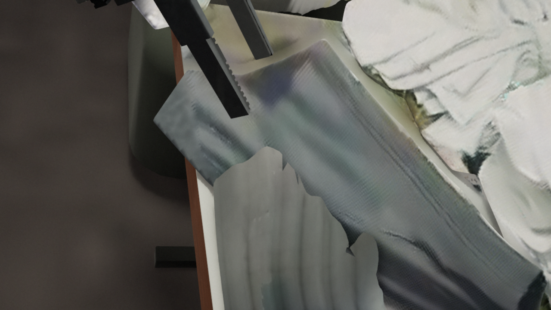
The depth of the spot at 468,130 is 95.1 centimeters.
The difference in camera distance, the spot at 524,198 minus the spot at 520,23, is -14.5 centimeters.
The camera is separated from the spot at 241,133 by 82.0 centimeters.
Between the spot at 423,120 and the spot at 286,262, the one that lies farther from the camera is the spot at 423,120.
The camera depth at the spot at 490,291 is 72.7 centimeters.
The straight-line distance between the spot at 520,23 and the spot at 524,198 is 32.1 centimeters.
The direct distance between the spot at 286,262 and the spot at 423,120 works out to 41.9 centimeters.
